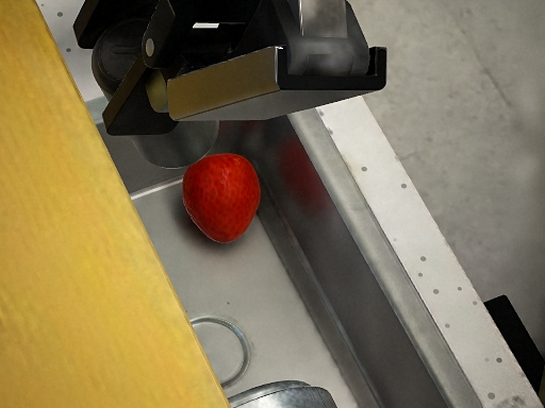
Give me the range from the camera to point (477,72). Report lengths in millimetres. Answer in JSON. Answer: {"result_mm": 1497}
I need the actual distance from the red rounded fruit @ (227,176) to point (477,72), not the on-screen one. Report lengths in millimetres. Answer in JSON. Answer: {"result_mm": 743}
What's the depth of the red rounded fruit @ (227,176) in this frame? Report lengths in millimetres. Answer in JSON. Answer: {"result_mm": 797}
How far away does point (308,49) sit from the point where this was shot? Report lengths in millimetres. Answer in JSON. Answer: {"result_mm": 360}
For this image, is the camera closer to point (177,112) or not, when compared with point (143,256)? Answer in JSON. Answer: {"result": false}
